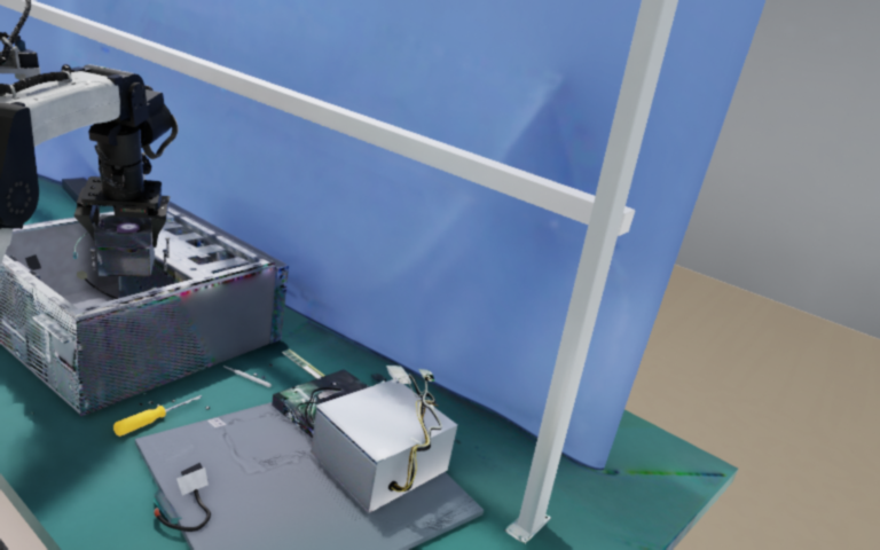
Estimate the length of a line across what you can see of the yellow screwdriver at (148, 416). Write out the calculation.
Physical size ≈ 13.8 cm
Edges: (114, 430), (201, 395)
Size in the image = sqrt((201 - 114)^2 + (430 - 395)^2) = 94 px
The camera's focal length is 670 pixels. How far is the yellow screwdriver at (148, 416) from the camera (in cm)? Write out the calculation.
Depth = focal length * physical size / size in the image = 670 * 13.8 / 94 = 98.4 cm
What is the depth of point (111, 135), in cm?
90.5
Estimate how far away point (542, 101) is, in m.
0.973
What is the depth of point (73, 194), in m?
1.699
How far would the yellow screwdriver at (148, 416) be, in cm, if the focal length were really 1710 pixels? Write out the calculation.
Depth = focal length * physical size / size in the image = 1710 * 13.8 / 94 = 251.0 cm
